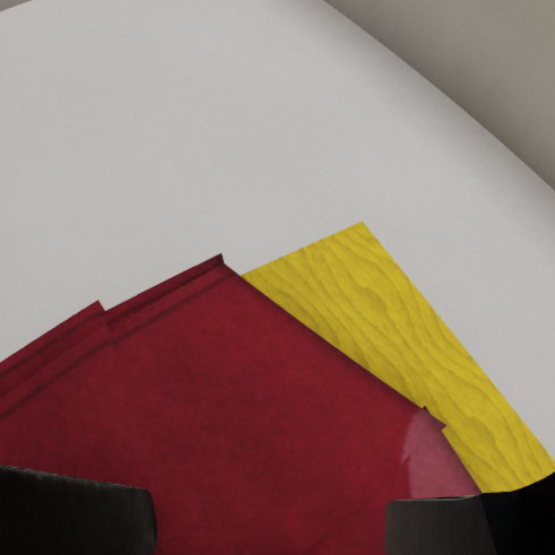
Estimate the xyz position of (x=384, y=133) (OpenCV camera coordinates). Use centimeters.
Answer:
(8.0, -10.8, 37.4)

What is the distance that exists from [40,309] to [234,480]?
19.2 cm

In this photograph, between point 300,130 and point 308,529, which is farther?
point 300,130

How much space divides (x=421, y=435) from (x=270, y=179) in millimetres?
227

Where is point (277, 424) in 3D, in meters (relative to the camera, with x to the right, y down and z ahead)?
(-0.001, 0.044, 0.151)

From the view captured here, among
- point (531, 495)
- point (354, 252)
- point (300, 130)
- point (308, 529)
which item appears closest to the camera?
point (531, 495)

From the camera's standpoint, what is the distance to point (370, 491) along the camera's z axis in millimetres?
143

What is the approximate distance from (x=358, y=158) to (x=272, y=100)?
87mm

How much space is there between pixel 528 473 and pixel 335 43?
0.400 metres

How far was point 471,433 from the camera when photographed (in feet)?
0.550

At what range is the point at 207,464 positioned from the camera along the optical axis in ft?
0.468

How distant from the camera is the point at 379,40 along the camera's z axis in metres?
0.447

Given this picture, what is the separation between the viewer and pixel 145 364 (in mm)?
157

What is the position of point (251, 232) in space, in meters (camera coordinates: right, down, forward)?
(-0.016, -0.027, 0.318)

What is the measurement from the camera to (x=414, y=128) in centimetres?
38.0

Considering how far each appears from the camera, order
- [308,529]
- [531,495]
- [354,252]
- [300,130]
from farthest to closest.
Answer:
[300,130]
[354,252]
[308,529]
[531,495]

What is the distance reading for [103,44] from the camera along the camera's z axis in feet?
1.383

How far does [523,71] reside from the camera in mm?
331

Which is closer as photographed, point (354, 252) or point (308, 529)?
point (308, 529)

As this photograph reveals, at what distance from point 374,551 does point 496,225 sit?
0.259 m

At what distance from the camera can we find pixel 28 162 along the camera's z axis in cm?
34.1

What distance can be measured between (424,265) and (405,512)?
0.269 metres
